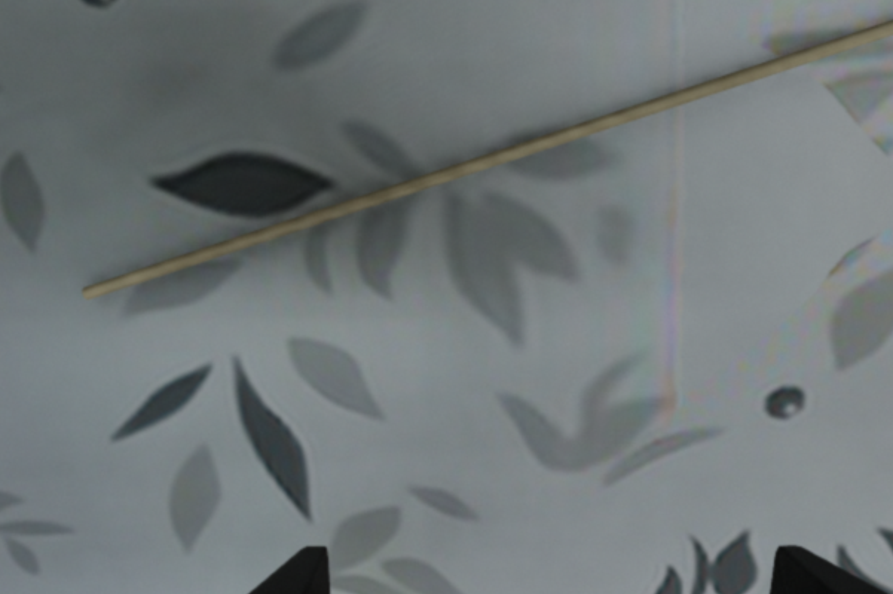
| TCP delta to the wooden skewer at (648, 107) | 2.7 centimetres to the right / 3.0 centimetres up / 11.8 centimetres forward |
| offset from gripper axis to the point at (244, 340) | 5.9 centimetres to the left / 2.4 centimetres down |
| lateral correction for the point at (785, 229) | 5.9 centimetres to the right |
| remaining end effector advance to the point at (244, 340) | 12.3 centimetres |
